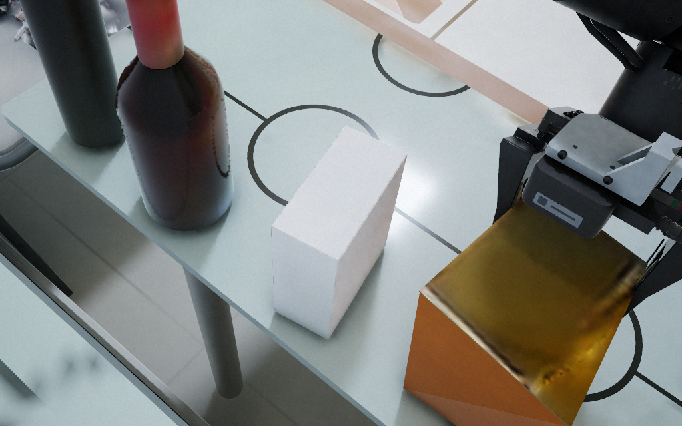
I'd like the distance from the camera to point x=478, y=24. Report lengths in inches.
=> 27.1 inches
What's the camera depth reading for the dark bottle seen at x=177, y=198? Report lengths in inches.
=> 19.1 inches
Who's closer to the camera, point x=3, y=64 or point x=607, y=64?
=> Point x=607, y=64
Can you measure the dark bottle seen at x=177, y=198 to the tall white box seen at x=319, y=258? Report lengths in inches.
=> 5.7 inches
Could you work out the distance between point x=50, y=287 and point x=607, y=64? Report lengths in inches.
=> 38.6 inches
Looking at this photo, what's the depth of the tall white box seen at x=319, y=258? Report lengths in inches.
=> 15.5 inches
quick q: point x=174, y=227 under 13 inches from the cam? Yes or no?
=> No
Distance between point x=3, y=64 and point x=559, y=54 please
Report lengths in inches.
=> 32.0 inches
